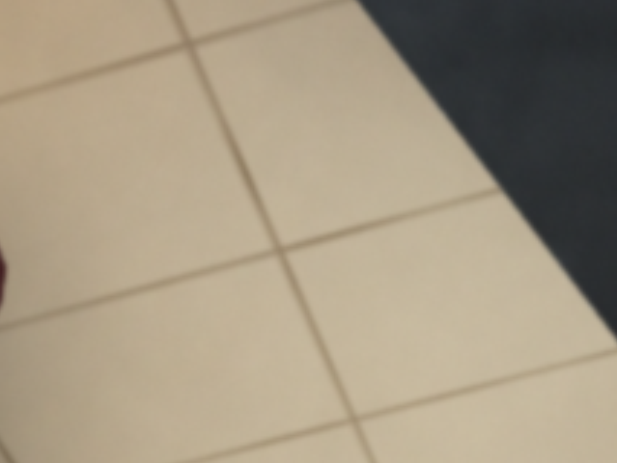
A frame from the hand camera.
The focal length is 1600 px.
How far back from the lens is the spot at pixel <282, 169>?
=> That's 123.5 cm.
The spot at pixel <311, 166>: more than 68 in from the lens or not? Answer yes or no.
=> no
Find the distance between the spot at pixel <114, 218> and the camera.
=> The camera is 126.0 cm from the spot at pixel <114, 218>.
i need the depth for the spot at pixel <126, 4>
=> Approximately 114.8 cm.
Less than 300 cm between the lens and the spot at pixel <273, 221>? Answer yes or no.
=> yes
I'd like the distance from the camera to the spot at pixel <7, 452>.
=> Somewhere near 140.8 cm.
